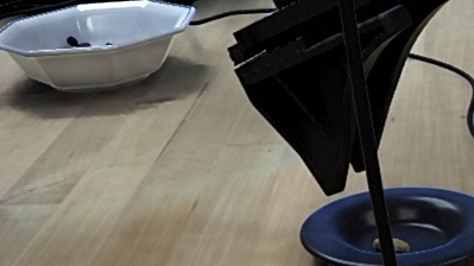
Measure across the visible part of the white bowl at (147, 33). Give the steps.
Actual size ≈ 13.4 cm
Opposite edges: (8, 53), (173, 41)
Size in pixels = √((173 - 8)² + (53 - 41)²) = 165 px
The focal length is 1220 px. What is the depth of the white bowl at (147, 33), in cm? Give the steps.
Distance from the camera = focal length · actual size / size in pixels = 1220 · 13.4 / 165 = 99.1 cm
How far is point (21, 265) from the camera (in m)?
0.696
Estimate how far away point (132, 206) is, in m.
0.769
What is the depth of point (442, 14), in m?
1.173
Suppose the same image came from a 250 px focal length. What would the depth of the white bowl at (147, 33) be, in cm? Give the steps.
Distance from the camera = focal length · actual size / size in pixels = 250 · 13.4 / 165 = 20.3 cm
